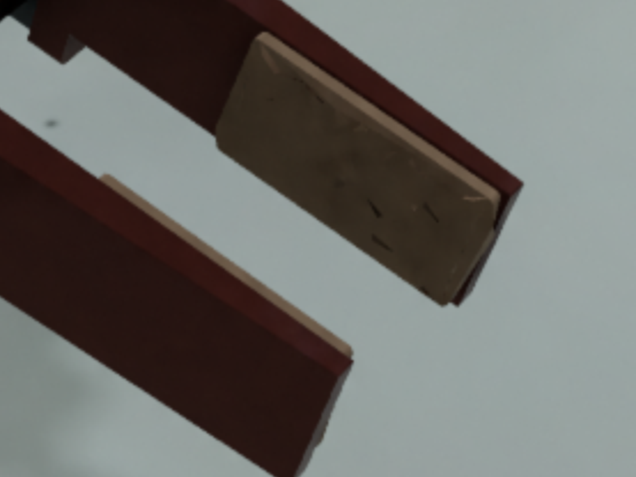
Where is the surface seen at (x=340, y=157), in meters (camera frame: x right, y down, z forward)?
(0.003, -0.011, 0.407)

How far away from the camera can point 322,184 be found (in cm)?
41.2

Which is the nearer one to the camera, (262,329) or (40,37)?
(262,329)

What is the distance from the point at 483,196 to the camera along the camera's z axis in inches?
15.62

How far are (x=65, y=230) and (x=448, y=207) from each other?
53mm

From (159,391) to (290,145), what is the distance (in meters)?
0.042

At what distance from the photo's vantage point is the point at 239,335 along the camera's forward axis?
375mm

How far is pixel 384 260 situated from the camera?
41.3 cm

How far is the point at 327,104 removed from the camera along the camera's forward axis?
40.3cm

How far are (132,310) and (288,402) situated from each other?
0.075ft

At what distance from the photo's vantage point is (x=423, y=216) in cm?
40.5

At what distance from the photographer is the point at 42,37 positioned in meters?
0.431

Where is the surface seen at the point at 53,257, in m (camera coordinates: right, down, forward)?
(-0.033, 0.002, 0.384)

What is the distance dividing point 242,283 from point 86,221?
0.068 feet

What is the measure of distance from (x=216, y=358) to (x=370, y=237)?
41mm

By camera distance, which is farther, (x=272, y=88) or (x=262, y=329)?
(x=272, y=88)

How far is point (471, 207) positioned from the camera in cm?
39.8

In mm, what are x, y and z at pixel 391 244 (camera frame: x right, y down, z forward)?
(10, 1, 411)

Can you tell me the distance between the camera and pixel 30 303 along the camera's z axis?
0.392 metres

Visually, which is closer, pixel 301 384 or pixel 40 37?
pixel 301 384

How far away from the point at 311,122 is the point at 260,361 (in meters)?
0.043
